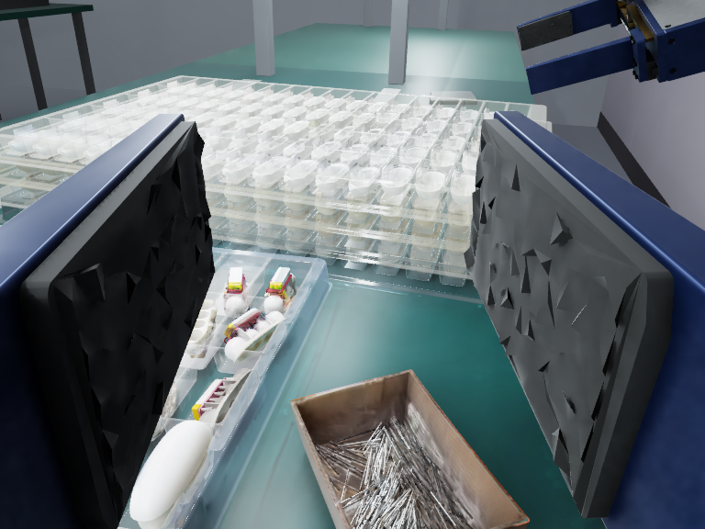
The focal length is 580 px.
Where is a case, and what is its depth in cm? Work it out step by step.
Position in the image: (155, 495)
Edge pixels: (137, 520), (202, 422)
Span in the image = √((202 - 137)² + (520 - 422)²) = 118 px
Real span ≈ 5.7 cm
Depth = focal length · real span / span in the image = 580 · 5.7 / 118 = 28.0 cm
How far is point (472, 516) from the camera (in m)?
0.29
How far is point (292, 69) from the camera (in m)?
1.56
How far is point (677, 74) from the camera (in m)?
0.48
